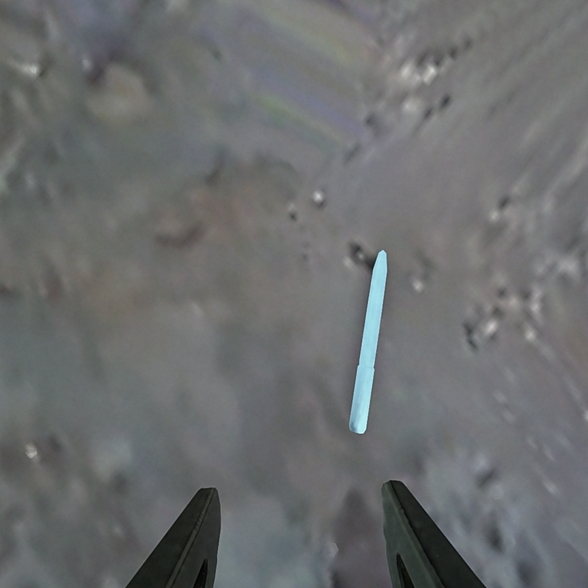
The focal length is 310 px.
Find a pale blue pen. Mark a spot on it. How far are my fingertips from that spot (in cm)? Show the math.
Where the fingertips would meet: at (300, 498), depth ≈ 8.8 cm
Pale blue pen: at (380, 275), depth ≈ 18.3 cm
Ahead = object depth - fingertip depth = 18.3 - 8.8 = 9.5 cm
Right of the fingertips ≈ 4.9 cm
Down from the fingertips ≈ -6.9 cm
Total distance = √(ahead² + right² + down²) = √(9.5² + 4.9² + (-6.9)²) = 12.7 cm
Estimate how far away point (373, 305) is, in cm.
18.1
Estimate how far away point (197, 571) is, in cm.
6.8
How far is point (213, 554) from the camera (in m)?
0.080
